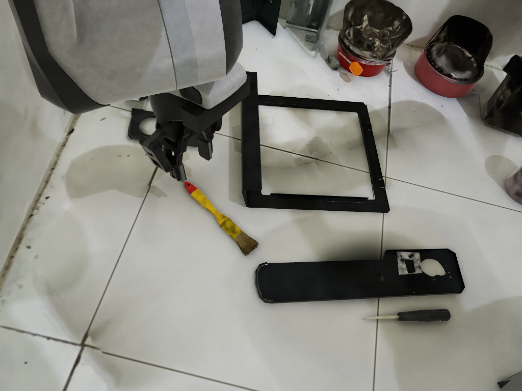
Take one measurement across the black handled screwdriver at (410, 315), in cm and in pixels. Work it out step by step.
True size ≈ 13.4 cm
Edge pixels: (364, 318), (450, 314)
Apparent size = √((450 - 364)² + (318 - 314)²) = 86 px
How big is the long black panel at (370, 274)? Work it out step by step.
True size ≈ 34.4 cm
Edge pixels: (255, 280), (460, 270)
Apparent size = √((460 - 255)² + (280 - 270)²) = 205 px
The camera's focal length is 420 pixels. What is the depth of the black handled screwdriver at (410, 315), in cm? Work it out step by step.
Distance from the camera = focal length × true size / apparent size = 420 × 13.4 / 86 = 65.4 cm
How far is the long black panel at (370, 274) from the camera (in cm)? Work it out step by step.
Distance from the camera = focal length × true size / apparent size = 420 × 34.4 / 205 = 70.5 cm
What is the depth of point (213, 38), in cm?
32.9
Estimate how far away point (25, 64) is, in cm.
30.7
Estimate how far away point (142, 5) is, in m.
0.31
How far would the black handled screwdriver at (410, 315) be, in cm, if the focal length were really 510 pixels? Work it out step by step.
Distance from the camera = focal length × true size / apparent size = 510 × 13.4 / 86 = 79.5 cm
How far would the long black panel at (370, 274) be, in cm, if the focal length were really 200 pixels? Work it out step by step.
Distance from the camera = focal length × true size / apparent size = 200 × 34.4 / 205 = 33.6 cm
